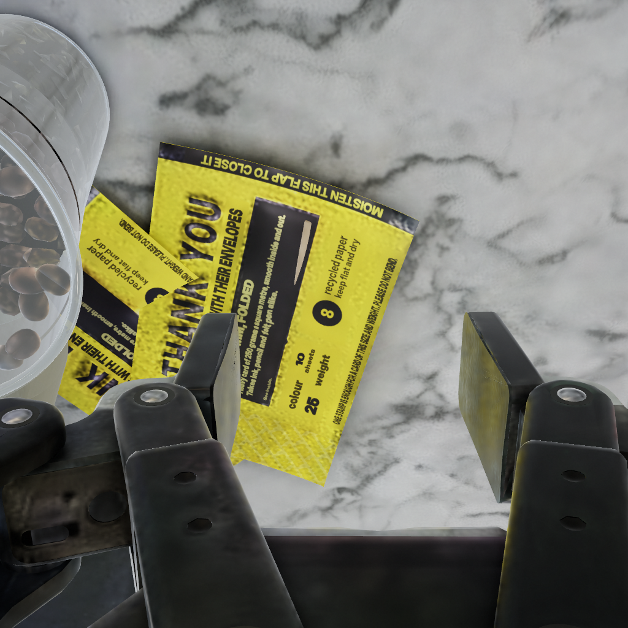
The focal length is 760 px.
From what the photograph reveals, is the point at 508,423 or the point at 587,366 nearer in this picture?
the point at 508,423

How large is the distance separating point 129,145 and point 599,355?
234mm

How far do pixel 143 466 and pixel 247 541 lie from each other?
1.9 centimetres

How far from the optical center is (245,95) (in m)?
0.288

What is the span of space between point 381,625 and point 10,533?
0.059 m

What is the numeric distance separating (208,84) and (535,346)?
7.52 inches

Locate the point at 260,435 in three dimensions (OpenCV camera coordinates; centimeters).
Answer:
(-2.6, 5.8, 36.4)

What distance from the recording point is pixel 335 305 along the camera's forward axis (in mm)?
319

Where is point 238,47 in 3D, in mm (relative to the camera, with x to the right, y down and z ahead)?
(-28, -98, 278)

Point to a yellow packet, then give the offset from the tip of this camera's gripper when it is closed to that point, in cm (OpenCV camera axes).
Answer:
(283,395), offset (-2.2, 3.0, 19.0)

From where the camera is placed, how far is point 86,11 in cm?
27.0

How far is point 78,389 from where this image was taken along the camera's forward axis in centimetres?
36.4

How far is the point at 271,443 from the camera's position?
36.6 centimetres

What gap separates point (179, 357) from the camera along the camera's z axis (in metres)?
0.347

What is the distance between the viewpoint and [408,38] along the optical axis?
27.8cm

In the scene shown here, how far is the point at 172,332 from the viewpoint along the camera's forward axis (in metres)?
0.340

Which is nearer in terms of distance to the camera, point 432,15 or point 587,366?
point 432,15

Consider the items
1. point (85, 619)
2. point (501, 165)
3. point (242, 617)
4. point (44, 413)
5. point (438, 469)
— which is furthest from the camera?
point (438, 469)
